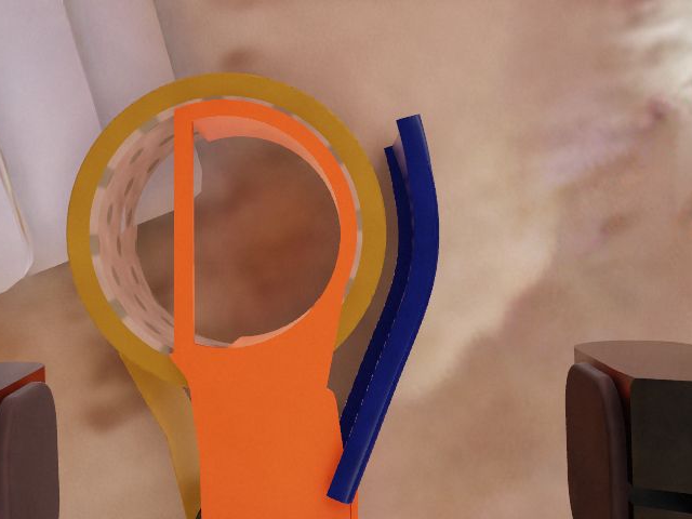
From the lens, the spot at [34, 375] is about 5.6 inches away.
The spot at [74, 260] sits 9.4 inches from the camera.
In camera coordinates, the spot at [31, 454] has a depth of 5.1 inches.
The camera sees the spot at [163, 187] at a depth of 11.1 inches.
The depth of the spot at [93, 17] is 10.8 inches.
